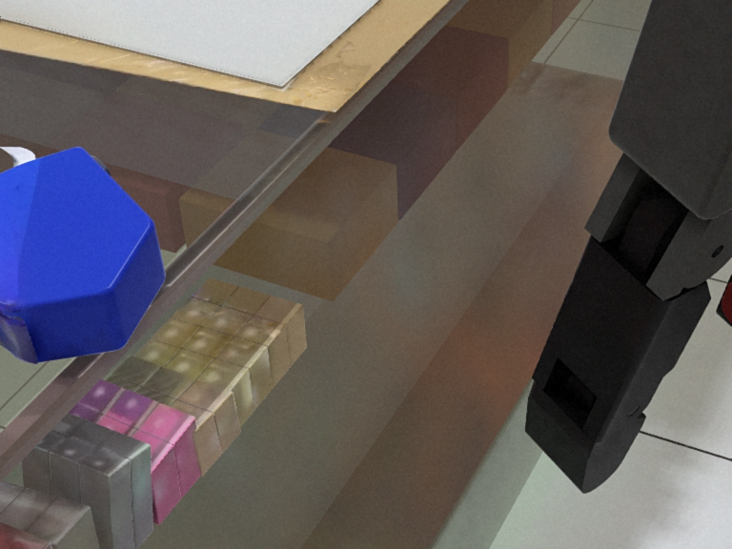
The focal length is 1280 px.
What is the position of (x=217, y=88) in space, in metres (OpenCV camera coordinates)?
(-0.108, -0.136, 0.934)

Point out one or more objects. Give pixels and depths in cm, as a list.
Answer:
- beige box [242, 385]: 89.9 cm
- tan rectangular sheet [390, 30]: 99.2 cm
- grey box [136, 484]: 80.7 cm
- blue price label gun [87, 280]: 69.7 cm

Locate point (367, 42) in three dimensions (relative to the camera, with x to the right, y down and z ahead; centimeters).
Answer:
(0.1, -17.8, 97.9)

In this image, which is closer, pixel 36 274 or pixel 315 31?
pixel 36 274

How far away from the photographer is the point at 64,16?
102.7 centimetres

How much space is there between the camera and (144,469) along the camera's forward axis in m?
0.809

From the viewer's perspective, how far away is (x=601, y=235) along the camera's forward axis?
1.526ft

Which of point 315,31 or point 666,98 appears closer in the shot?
point 666,98

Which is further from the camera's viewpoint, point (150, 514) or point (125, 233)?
point (150, 514)

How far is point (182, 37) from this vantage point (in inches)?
39.00

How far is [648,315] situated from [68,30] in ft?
2.210

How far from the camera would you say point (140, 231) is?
730 mm

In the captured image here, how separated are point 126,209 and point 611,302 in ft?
1.178

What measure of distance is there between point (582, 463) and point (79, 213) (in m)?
0.351

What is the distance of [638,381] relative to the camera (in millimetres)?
498

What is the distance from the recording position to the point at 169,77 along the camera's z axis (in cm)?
94.9

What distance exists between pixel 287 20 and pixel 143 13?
0.119m

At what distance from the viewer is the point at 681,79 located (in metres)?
0.393
